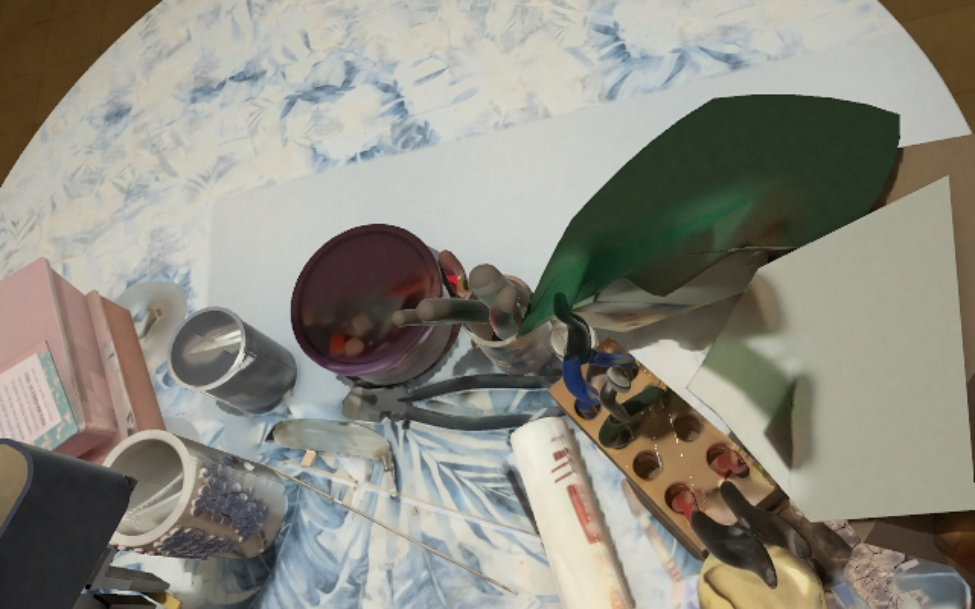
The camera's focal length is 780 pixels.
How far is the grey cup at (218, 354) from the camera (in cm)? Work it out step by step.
True size ≈ 12.5 cm
Edges: (175, 333), (291, 391)
Apparent size = √((291 − 175)² + (391 − 333)²) = 130 px
Distance = focal length × true size / apparent size = 780 × 12.5 / 130 = 75.0 cm
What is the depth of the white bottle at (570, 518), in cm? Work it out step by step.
True size ≈ 5.0 cm
Edges: (539, 530), (596, 509)
Apparent size = √((596 − 539)² + (530 − 509)²) = 61 px
Distance = focal length × true size / apparent size = 780 × 5.0 / 61 = 63.9 cm
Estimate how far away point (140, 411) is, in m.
0.796
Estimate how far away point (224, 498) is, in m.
0.650
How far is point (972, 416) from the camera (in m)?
0.524
